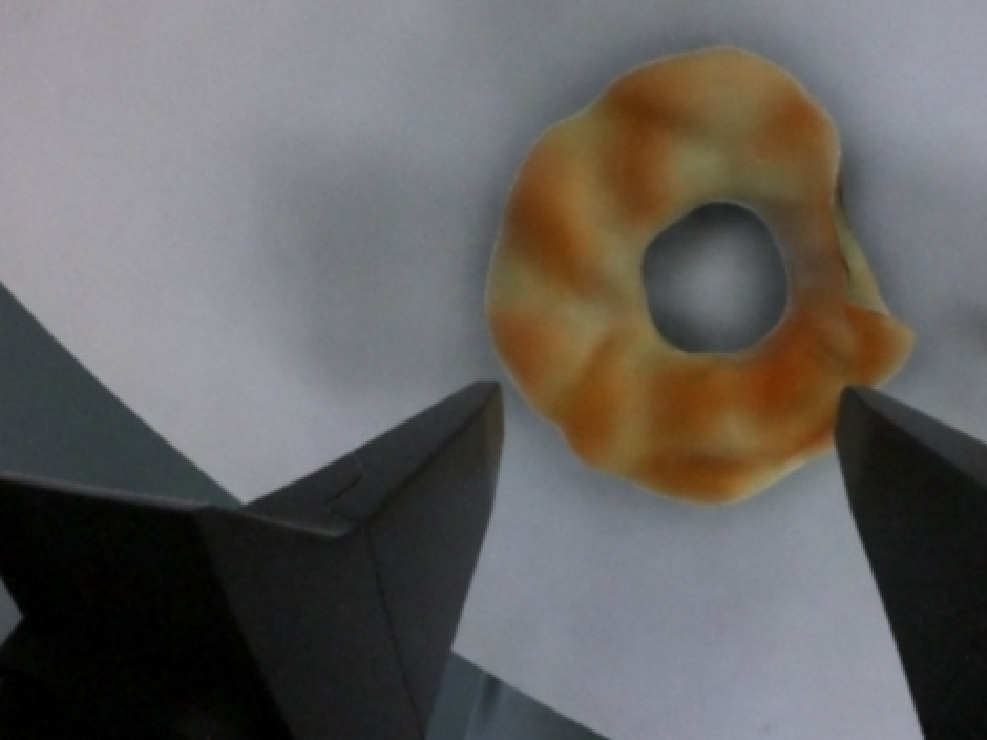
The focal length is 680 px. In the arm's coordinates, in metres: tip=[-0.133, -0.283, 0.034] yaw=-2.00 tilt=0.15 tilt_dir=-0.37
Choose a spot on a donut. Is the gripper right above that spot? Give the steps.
Donut: pixel (702, 141)
Where the gripper would land: (661, 350)
Error right in the picture ~ 0.008 m
Error up in the picture ~ 0.045 m
Picture right, in the arm's axes = (cos(yaw), sin(yaw)) = (cos(-2.00), sin(-2.00)) = (-0.416, -0.909)
Picture up, in the arm's axes = (-sin(yaw), cos(yaw)) = (0.909, -0.416)
Move = error right * picture right + error up * picture up = 0.008 * (-0.416, -0.909) + 0.045 * (0.909, -0.416) = (0.038, -0.026) m
Target = tip + move = (-0.133, -0.283) + (0.038, -0.026) = (-0.095, -0.309) m
Length of the move = sqrt(0.038**2 + (-0.026)**2) = 0.046 m
Lined up (within 0.02 m)? 0.046 >= 0.02, so no
